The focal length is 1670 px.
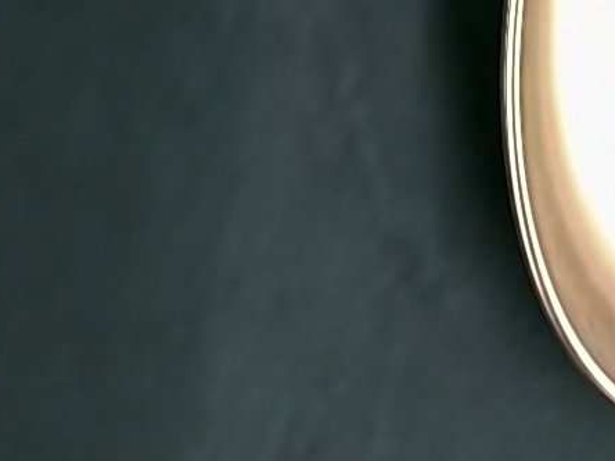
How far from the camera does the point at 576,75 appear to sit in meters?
0.216

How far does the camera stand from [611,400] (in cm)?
21.9

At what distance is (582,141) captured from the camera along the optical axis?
22.0 centimetres

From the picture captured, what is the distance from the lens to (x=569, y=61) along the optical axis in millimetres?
214

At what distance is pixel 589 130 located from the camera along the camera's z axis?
0.724ft

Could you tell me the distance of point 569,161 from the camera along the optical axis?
219mm

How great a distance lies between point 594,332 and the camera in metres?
0.222

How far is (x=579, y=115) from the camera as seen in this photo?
218 millimetres
